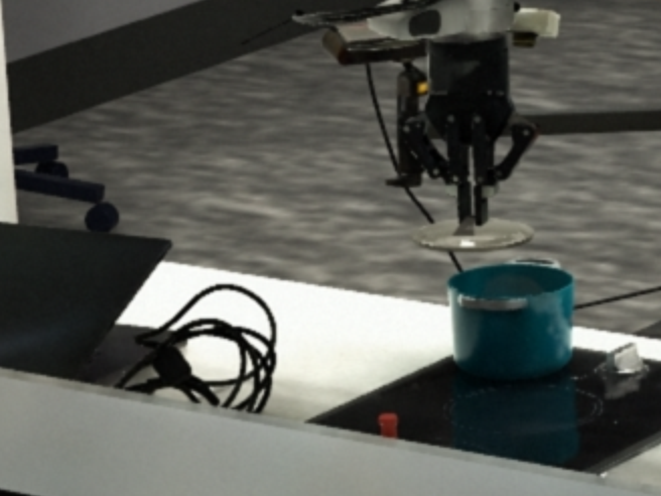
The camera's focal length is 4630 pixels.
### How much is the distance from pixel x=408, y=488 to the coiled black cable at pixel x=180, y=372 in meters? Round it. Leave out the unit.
0.5

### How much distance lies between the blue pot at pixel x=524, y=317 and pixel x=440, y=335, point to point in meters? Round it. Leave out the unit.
0.2

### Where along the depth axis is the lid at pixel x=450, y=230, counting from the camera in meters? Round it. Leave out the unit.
4.2

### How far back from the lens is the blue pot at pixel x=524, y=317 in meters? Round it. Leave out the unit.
4.1

